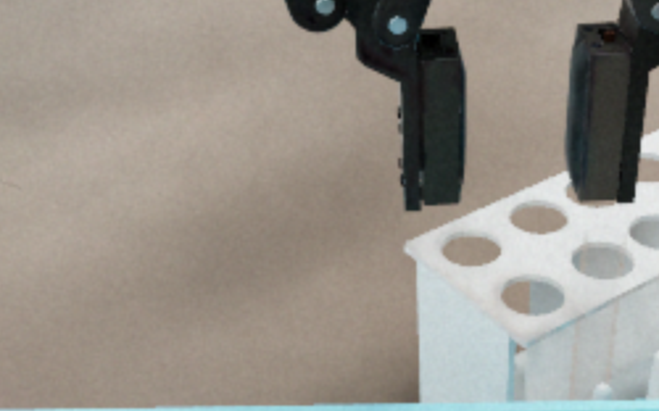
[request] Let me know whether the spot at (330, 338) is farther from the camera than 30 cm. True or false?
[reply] True
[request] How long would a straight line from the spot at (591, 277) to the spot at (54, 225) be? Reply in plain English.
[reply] Roughly 33.1 cm.
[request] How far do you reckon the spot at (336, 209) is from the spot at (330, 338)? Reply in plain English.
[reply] I'd say 10.7 cm.
